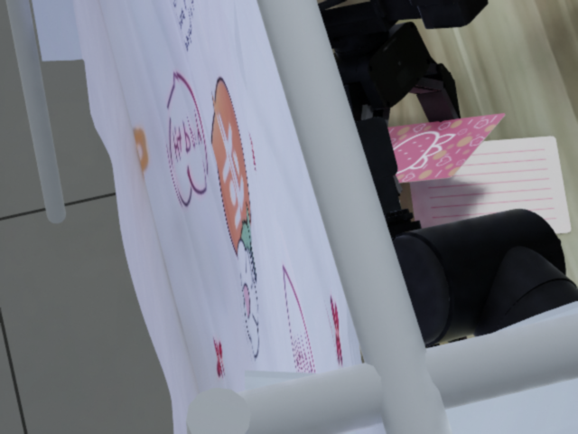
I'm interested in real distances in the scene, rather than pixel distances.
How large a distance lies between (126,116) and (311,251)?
3.174 ft

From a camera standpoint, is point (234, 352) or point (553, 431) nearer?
point (553, 431)

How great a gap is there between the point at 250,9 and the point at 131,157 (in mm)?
989

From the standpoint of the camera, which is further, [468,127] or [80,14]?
[80,14]

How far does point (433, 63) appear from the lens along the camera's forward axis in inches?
73.17

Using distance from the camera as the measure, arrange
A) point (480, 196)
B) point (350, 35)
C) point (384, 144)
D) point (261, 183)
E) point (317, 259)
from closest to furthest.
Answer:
1. point (317, 259)
2. point (261, 183)
3. point (384, 144)
4. point (350, 35)
5. point (480, 196)

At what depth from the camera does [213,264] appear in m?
1.746

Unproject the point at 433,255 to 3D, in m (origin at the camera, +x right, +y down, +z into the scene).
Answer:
(0.096, 0.026, 1.464)

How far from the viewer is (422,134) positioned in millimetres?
1869

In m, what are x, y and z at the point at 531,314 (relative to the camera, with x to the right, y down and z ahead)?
(0.161, 0.064, 1.458)

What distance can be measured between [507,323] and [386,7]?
1.223 feet

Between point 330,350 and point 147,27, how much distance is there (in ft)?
2.848

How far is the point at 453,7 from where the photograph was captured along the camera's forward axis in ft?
5.588

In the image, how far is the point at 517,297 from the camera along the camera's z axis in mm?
1467

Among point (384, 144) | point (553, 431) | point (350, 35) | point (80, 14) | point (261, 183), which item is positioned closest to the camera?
point (553, 431)

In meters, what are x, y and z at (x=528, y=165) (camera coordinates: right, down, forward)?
(0.214, -0.045, 1.962)

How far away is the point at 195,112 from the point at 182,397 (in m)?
0.345

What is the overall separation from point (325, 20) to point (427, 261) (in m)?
0.399

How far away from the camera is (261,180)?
4.073ft

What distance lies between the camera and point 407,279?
147.9 cm

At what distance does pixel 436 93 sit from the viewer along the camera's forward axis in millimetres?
1861

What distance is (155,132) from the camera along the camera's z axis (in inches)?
74.51

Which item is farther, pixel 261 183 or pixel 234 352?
pixel 234 352
